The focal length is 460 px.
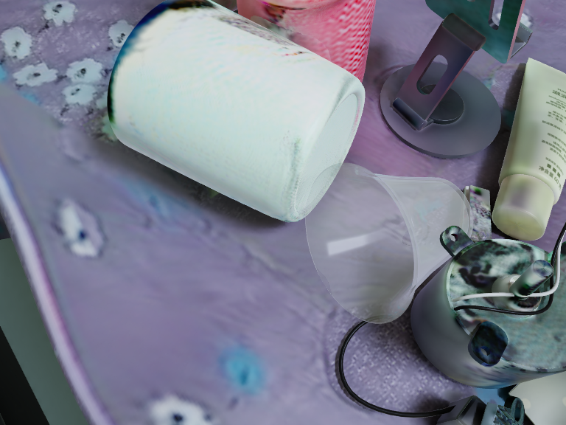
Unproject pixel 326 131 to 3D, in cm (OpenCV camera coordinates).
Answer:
(2.1, -3.9, 22.0)

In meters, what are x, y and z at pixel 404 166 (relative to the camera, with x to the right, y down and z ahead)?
(0.077, -0.029, 0.288)

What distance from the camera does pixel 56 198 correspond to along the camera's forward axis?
0.854 feet

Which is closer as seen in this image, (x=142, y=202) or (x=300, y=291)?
(x=300, y=291)

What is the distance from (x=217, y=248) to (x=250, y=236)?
0.020m

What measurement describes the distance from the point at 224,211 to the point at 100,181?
75 millimetres

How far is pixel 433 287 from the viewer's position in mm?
209

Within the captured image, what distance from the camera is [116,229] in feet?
0.824

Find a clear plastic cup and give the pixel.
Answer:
(374, 263)

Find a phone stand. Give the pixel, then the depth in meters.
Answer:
[455, 114], 0.302 meters

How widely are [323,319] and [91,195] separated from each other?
0.148m

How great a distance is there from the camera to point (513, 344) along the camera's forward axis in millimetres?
183

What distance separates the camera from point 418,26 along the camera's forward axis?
13.78 inches

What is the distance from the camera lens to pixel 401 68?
0.325 m

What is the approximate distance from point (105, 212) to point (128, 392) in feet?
0.318

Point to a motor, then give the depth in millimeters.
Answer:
[496, 338], 182 millimeters

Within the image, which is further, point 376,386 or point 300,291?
point 300,291

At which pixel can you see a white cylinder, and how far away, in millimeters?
(273, 105), 201 millimeters

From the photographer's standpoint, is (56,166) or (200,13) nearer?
(200,13)

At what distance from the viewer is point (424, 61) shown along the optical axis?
0.926 feet

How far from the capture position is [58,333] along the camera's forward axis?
0.228 meters
